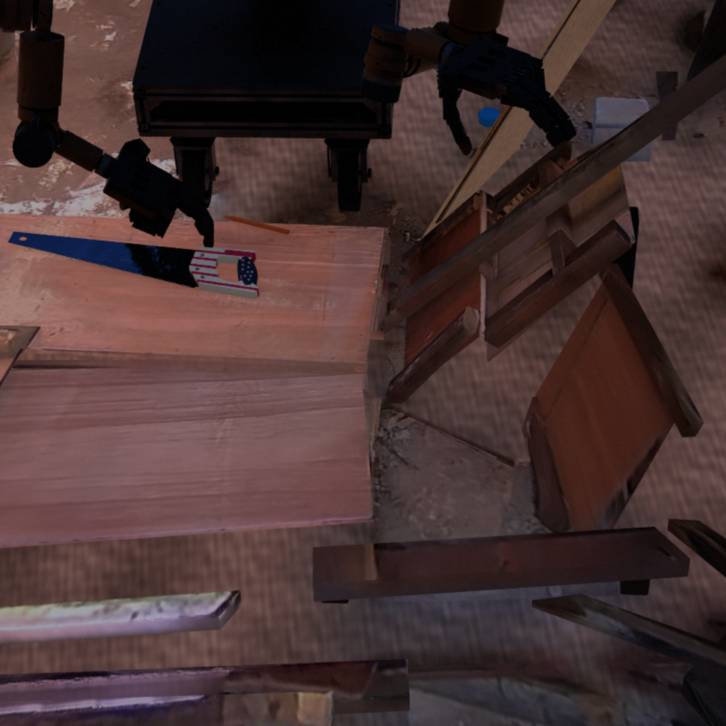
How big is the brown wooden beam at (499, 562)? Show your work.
Physical size ≈ 64.9 cm
Opposite edges: (312, 574), (682, 551)
Apparent size = sqrt((682 - 312)^2 + (574 - 551)^2) = 371 px
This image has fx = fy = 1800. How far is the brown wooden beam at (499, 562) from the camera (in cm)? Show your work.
Depth = focal length * physical size / apparent size = 1800 * 64.9 / 371 = 314.9 cm
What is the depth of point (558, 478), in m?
3.369
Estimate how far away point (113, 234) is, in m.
3.762
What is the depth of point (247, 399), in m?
3.408
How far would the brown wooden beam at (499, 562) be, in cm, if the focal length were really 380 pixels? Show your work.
Depth = focal length * physical size / apparent size = 380 * 64.9 / 371 = 66.5 cm
